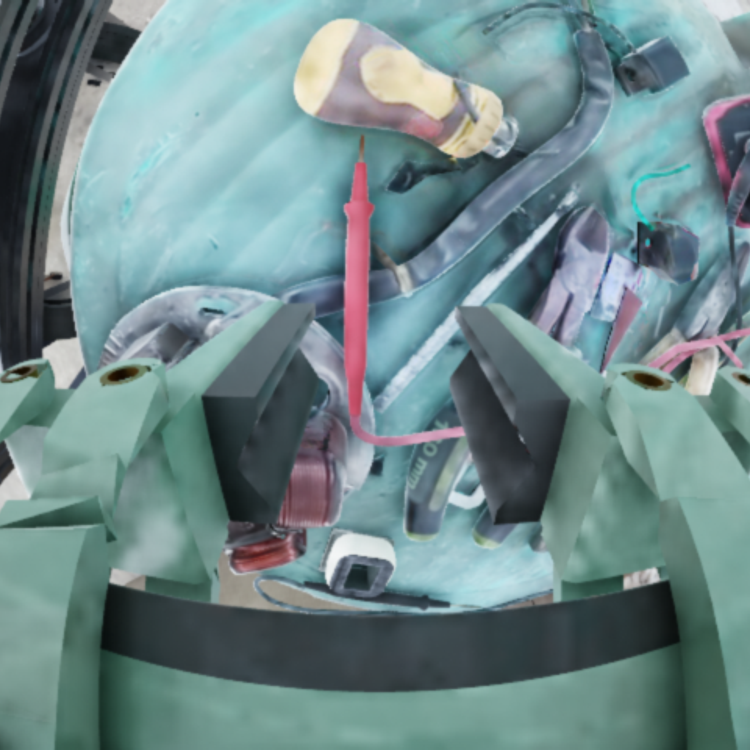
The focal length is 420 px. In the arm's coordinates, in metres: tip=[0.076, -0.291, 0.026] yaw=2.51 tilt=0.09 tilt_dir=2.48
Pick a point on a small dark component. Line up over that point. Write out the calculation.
Small dark component: at (663, 53)
Going straight down, the gripper lands at: (371, 299)
Error right in the picture ≈ 0.114 m
Error up in the picture ≈ 0.114 m
Picture right, in the arm's axes = (cos(yaw), sin(yaw)) = (cos(2.51), sin(2.51)) = (-0.807, 0.590)
Picture up, in the arm's axes = (-sin(yaw), cos(yaw)) = (-0.590, -0.807)
Move = error right × picture right + error up × picture up = 0.114 × (-0.807, 0.590) + 0.114 × (-0.590, -0.807) = (-0.159, -0.025) m
Goal = tip + move = (0.076, -0.291) + (-0.159, -0.025) = (-0.083, -0.316) m
Length of the move = √((-0.159)² + (-0.025)²) = 0.161 m
Lined up to begin with (within 0.02 m)? 0.161 ≥ 0.02, so no
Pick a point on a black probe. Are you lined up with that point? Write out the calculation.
Black probe: at (413, 602)
Going straight down, the gripper lands at: (371, 299)
Error right in the picture ≈ 0.023 m
Error up in the picture ≈ -0.172 m
Picture right, in the arm's axes = (cos(yaw), sin(yaw)) = (cos(2.51), sin(2.51)) = (-0.807, 0.590)
Picture up, in the arm's axes = (-sin(yaw), cos(yaw)) = (-0.590, -0.807)
Move = error right × picture right + error up × picture up = 0.023 × (-0.807, 0.590) + (-0.172) × (-0.590, -0.807) = (0.083, 0.152) m
Goal = tip + move = (0.076, -0.291) + (0.083, 0.152) = (0.159, -0.139) m
Length of the move = √(0.083² + 0.152²) = 0.173 m
Lined up (within 0.02 m)? 0.173 ≥ 0.02, so no
